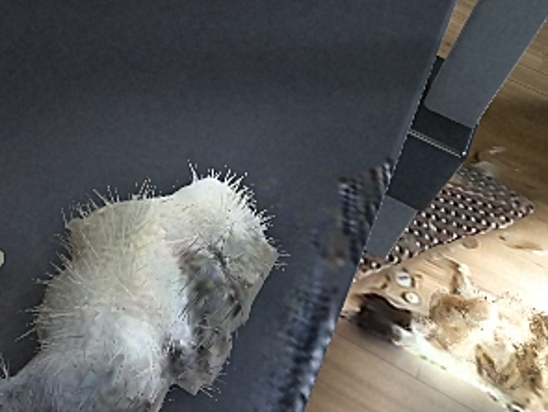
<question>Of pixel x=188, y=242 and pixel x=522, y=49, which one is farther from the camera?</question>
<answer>pixel x=522, y=49</answer>
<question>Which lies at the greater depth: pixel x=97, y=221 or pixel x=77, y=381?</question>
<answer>pixel x=97, y=221</answer>
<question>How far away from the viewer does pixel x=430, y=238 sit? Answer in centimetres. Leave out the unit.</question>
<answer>109.0</answer>
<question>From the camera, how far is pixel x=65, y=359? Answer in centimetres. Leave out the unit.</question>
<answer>12.0</answer>
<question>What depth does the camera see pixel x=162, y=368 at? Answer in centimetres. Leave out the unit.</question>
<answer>12.7</answer>
